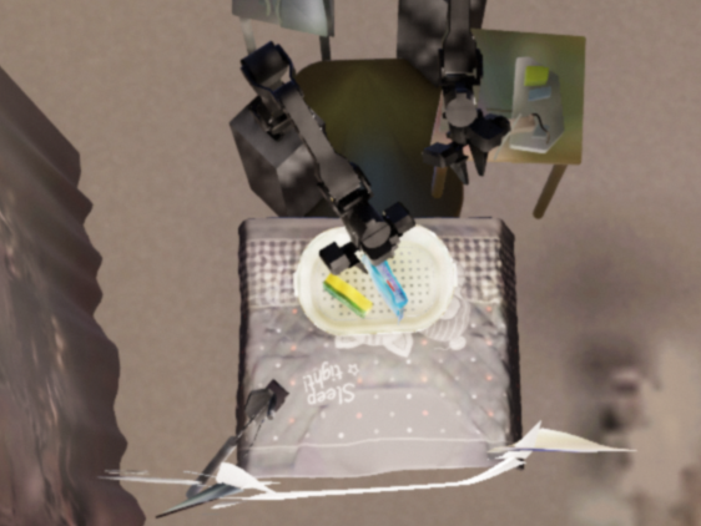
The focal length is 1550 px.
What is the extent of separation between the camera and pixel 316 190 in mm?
3592

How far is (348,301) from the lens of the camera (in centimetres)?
300.4

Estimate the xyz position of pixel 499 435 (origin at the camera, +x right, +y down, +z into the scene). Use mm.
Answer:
(291, 338, 3026)

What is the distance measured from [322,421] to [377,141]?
941mm

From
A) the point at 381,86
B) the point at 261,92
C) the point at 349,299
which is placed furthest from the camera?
the point at 381,86

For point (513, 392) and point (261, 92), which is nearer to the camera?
point (261, 92)

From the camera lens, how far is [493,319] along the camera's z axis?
3.075 m

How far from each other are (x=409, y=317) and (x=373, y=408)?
0.194m

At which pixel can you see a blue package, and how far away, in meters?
(378, 273), 3.012 meters

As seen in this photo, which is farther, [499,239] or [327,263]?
[499,239]

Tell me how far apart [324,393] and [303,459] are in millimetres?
136

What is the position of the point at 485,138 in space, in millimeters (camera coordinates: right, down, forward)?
(250, -230, 2858)

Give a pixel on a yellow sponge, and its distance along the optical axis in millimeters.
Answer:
(352,302), 3007 millimeters

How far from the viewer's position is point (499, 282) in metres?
3.088

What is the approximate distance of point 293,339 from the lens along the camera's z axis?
307.0cm

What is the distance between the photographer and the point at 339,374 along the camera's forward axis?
305.6 cm

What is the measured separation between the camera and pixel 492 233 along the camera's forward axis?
3107 millimetres

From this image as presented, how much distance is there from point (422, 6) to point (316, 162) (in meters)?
0.719

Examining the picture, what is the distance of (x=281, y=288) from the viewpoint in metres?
3.092
